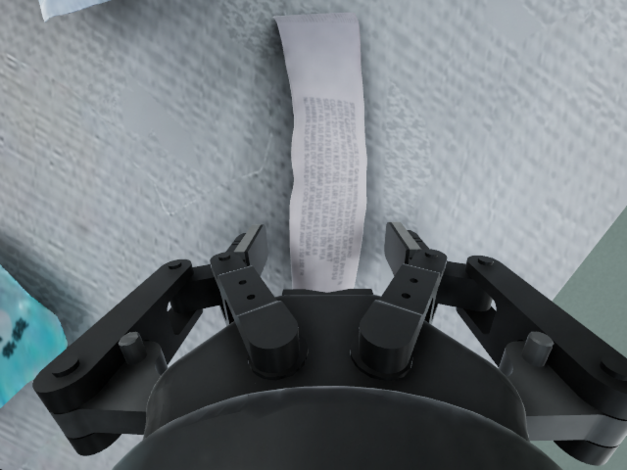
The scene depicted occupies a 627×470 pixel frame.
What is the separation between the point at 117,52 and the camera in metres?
0.157

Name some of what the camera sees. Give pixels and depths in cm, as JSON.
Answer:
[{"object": "white tube", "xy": [321, 209], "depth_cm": 14.2}]

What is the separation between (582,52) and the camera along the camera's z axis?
148 millimetres

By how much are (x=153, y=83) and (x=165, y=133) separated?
2.9cm

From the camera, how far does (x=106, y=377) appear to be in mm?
67

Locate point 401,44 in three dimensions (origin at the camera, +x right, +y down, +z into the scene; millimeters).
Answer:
(50, -109, 151)

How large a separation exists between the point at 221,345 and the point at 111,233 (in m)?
0.158

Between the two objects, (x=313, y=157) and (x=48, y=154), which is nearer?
(x=313, y=157)

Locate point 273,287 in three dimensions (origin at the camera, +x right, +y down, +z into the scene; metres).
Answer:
(-0.027, 0.036, 0.180)

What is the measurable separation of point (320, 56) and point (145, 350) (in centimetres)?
15.3

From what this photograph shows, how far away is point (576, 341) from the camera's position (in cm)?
6.5

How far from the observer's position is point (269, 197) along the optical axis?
0.554 ft

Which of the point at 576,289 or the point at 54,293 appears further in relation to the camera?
the point at 576,289

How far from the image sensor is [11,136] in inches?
6.60

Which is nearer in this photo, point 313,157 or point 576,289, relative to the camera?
point 313,157

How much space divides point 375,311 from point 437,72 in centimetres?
15.3

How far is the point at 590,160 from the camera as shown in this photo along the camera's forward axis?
0.158 meters

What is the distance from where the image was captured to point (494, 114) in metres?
0.156
